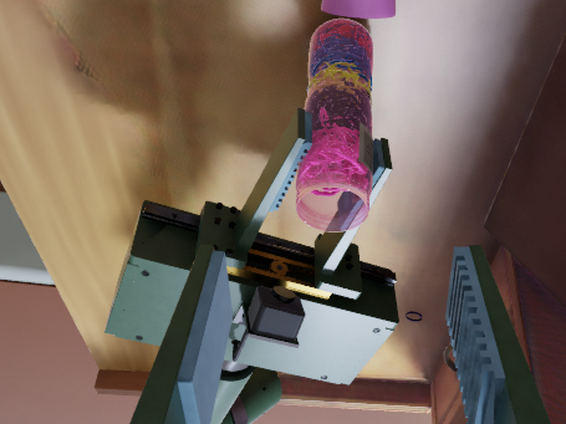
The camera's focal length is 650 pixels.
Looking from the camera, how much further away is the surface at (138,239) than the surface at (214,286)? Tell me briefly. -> Close to 18.3 cm.
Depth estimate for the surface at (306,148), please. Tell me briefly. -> Around 29.6 cm.
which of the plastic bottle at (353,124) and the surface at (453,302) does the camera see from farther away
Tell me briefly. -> I'd go with the plastic bottle at (353,124).
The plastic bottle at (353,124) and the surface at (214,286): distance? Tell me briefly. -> Somewhere around 16.4 cm.
